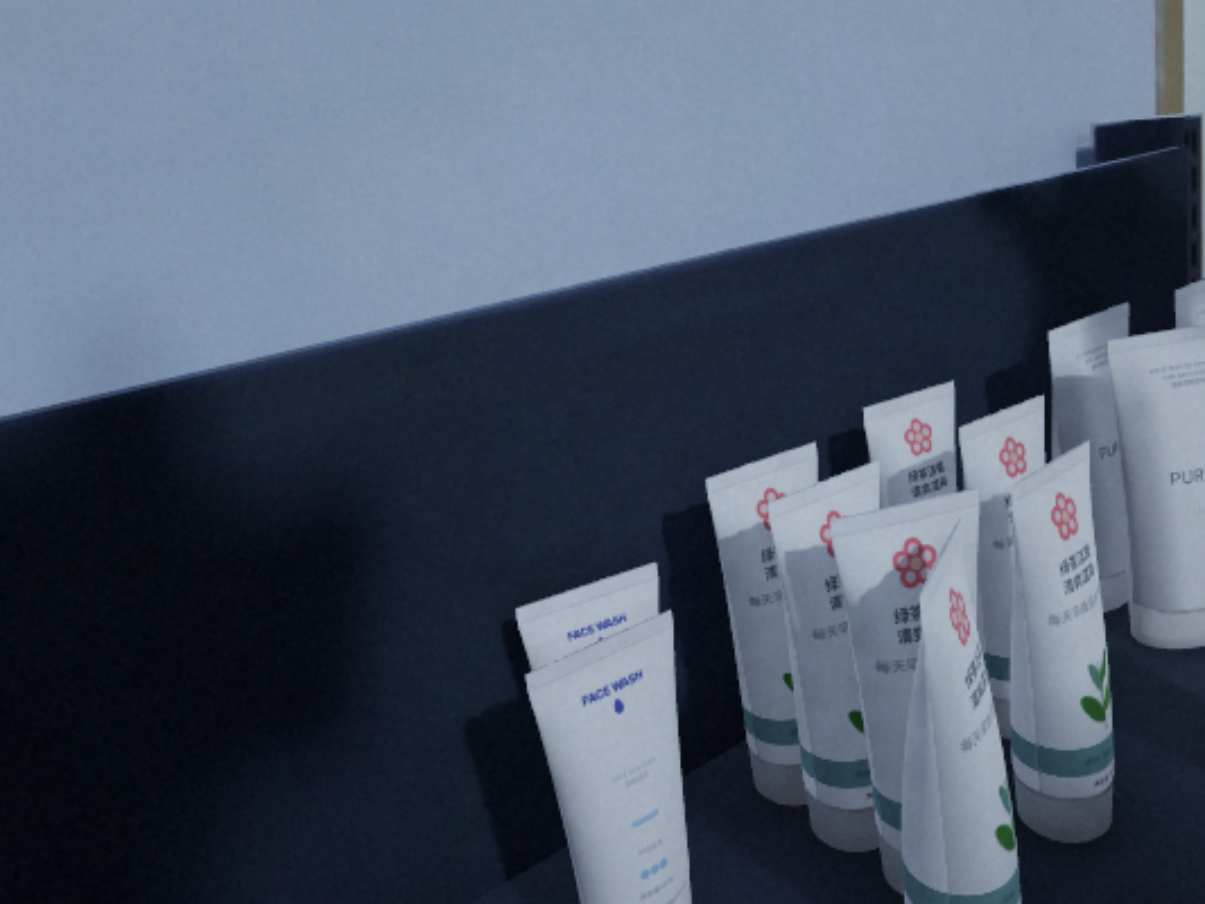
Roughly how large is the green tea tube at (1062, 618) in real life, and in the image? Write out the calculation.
Physical size ≈ 15.4 cm
Opposite edges: (1062, 454), (1062, 842)
Size in the image = 842 - 454 = 388 px
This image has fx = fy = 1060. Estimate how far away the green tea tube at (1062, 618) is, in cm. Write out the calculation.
Depth = focal length · physical size / size in the image = 1060 · 15.4 / 388 = 42.1 cm
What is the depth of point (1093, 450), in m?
0.57
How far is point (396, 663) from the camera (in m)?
0.40
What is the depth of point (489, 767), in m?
0.42
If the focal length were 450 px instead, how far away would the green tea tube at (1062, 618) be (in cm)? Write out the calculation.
Depth = focal length · physical size / size in the image = 450 · 15.4 / 388 = 17.9 cm
